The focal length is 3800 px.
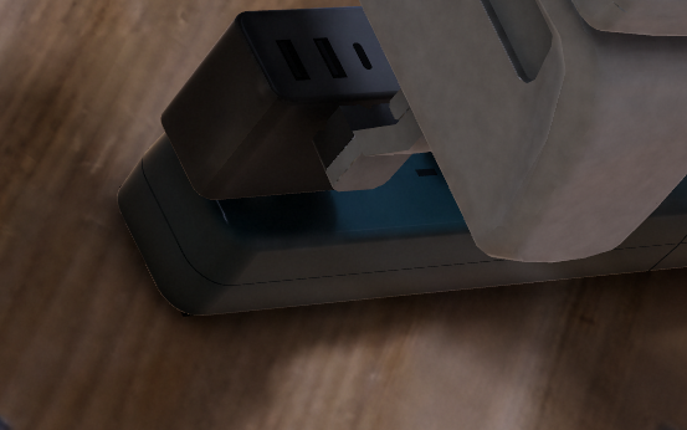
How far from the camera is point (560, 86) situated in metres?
0.864

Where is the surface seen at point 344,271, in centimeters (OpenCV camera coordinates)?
(0.0, 1.5, 102.6)

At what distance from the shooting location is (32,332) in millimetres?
976

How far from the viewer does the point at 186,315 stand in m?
1.009

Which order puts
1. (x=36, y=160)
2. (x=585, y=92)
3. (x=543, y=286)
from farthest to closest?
(x=543, y=286), (x=36, y=160), (x=585, y=92)

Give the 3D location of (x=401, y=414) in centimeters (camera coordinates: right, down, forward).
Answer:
(1.6, 5.4, 103.3)

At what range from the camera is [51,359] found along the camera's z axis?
973 mm

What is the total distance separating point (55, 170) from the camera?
3.335 ft

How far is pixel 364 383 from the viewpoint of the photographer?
1.032 metres

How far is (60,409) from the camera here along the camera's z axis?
0.964 m

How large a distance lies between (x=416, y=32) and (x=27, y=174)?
14.5 centimetres

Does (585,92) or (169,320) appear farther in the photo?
(169,320)

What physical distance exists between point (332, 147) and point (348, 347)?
9.8cm

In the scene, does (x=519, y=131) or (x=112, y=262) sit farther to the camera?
(x=112, y=262)

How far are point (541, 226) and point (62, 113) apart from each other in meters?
0.195

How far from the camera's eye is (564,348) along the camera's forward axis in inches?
42.78

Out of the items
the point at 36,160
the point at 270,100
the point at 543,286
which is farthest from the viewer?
the point at 543,286

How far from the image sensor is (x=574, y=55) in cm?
85.8

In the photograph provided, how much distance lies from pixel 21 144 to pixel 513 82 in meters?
0.181

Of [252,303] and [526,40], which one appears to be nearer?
[526,40]

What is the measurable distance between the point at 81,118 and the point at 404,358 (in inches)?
4.36

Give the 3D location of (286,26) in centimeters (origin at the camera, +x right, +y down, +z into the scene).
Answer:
(-1.5, -4.8, 96.9)
